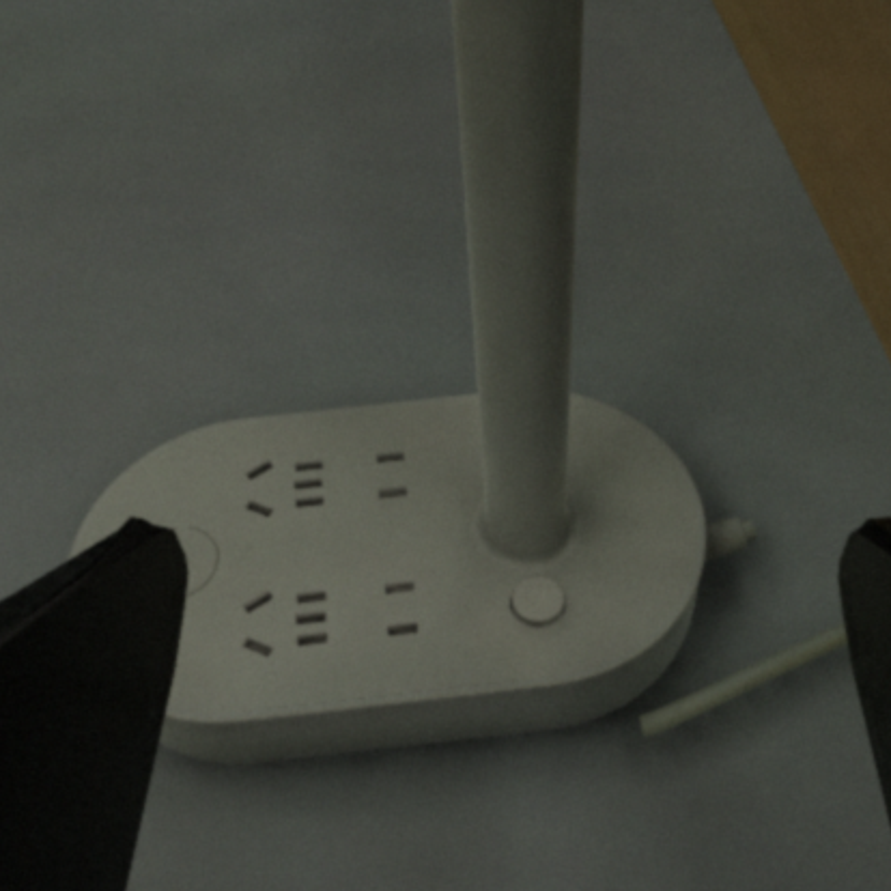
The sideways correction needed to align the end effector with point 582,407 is 1.0 in right.
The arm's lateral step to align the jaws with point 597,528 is 1.1 in right.
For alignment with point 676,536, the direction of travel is right.
